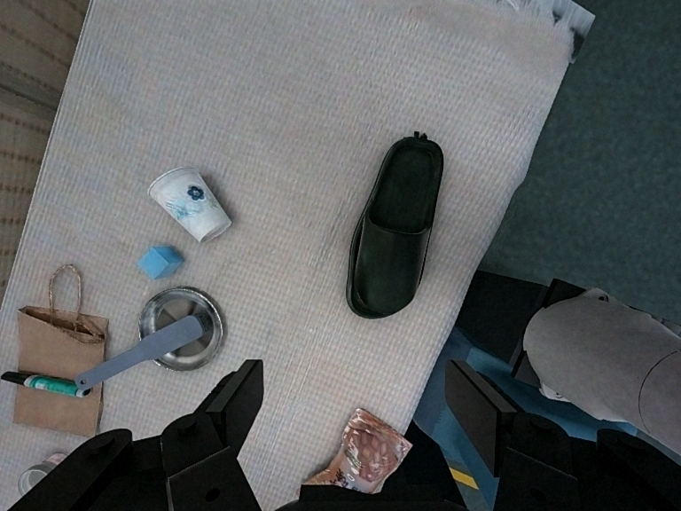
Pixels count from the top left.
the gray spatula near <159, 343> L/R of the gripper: left
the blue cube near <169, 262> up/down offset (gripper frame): up 31 mm
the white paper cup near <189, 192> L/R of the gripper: left
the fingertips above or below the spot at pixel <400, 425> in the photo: above
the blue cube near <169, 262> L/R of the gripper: left
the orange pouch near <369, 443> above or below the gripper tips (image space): below
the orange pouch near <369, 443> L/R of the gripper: right
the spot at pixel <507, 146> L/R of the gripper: right
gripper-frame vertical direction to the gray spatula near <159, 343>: down
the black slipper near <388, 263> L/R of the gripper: right
